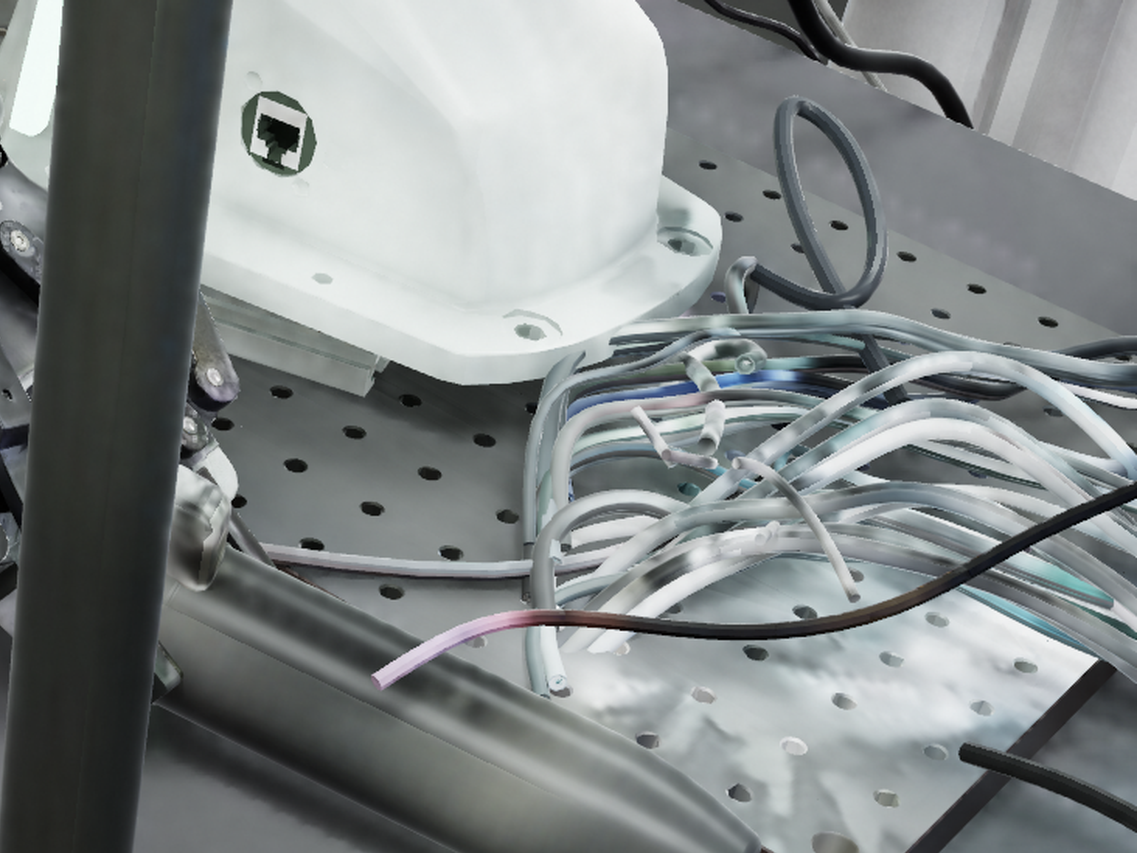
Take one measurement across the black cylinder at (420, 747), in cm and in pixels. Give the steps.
Real span ≈ 3.9 cm
Opposite edges: (379, 815), (472, 663)
Span in the image = √((472 - 379)² + (815 - 663)²) = 178 px
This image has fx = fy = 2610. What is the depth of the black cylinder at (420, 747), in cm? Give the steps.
Distance from the camera = focal length · real span / span in the image = 2610 · 3.9 / 178 = 57.2 cm
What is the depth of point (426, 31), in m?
0.672
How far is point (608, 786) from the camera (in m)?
0.546
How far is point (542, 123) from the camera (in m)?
0.681
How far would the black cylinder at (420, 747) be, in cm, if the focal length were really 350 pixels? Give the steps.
Distance from the camera = focal length · real span / span in the image = 350 · 3.9 / 178 = 7.7 cm
